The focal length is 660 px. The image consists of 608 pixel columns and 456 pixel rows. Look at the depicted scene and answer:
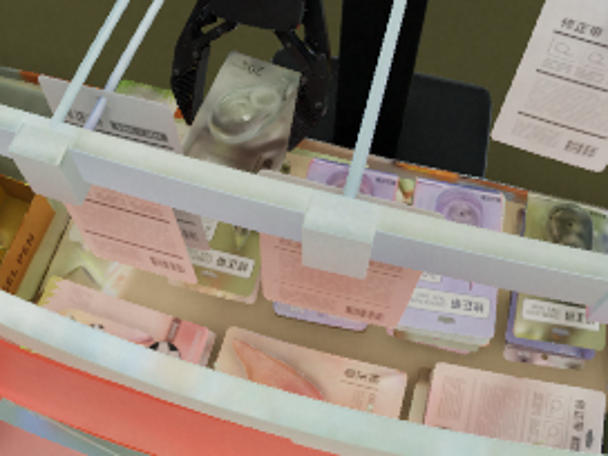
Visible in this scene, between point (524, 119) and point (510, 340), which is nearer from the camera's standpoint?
point (524, 119)

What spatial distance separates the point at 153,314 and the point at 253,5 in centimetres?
28.2

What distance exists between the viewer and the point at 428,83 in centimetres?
158.5

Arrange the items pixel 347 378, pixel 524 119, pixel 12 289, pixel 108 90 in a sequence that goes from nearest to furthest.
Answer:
pixel 108 90 → pixel 524 119 → pixel 347 378 → pixel 12 289

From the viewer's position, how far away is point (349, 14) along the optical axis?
44.09 inches

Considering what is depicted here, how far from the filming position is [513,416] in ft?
1.660

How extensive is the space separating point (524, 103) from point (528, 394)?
9.44 inches

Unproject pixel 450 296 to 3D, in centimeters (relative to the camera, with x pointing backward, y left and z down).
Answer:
(-57.4, -12.8, 6.2)

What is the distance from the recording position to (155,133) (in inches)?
13.22

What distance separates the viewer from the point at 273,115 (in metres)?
0.601

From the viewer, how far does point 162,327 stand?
0.575 meters

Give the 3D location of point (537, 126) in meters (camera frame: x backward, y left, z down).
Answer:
(-0.454, -0.169, -0.071)

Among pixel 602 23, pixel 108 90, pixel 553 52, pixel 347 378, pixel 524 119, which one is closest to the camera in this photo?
pixel 108 90

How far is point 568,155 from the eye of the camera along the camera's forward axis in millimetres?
467

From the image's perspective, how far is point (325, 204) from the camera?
26.0cm

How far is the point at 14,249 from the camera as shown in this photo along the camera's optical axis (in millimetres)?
598

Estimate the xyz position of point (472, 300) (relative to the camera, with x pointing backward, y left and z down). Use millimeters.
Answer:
(-572, -148, 66)

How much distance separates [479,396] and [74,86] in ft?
1.283

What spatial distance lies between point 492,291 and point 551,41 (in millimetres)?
261

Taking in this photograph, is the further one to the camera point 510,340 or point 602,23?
point 510,340

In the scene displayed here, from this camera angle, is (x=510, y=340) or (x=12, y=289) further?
(x=12, y=289)

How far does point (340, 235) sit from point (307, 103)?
0.328m

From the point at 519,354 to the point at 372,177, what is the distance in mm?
219
